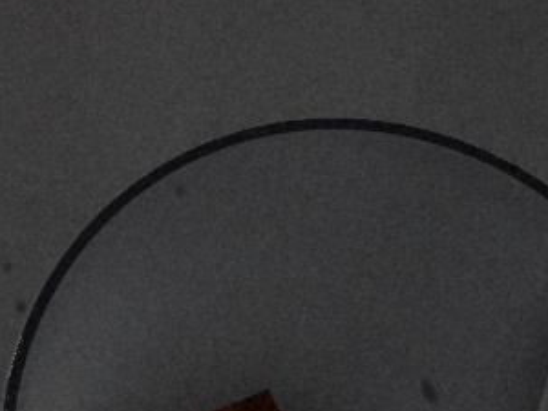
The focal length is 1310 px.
Q1. Need depth of the point at (198, 128) from the camera. I need it in centimeters. Return JSON.
A1. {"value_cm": 33.9}

Q2. So how far away from us is the point at (371, 57) in this picture, in centimeters? Return JSON.
A2. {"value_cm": 35.4}

Q3. Range to the point at (88, 79), in centimeters? Return JSON.
A3. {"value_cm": 33.9}

Q4. Find the depth of the point at (72, 90). I need it in centimeters. Return JSON.
A4. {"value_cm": 33.7}

Q5. What distance is the point at (415, 108) from the camera at, in centimeters? Return JSON.
A5. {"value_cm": 35.0}

